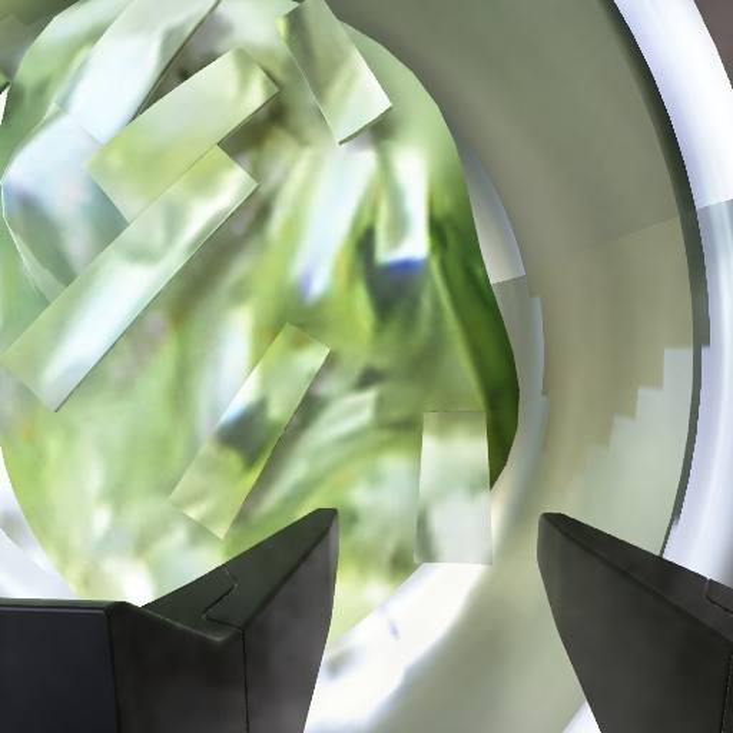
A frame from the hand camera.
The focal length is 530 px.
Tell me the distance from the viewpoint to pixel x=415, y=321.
Around 6.7 in

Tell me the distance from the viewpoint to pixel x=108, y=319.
Around 6.4 in

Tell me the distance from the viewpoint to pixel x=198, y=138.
Around 6.5 in

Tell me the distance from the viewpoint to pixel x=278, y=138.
Around 7.0 in

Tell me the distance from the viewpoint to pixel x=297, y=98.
Around 7.1 in

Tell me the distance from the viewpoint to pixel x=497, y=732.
Around 5.7 in

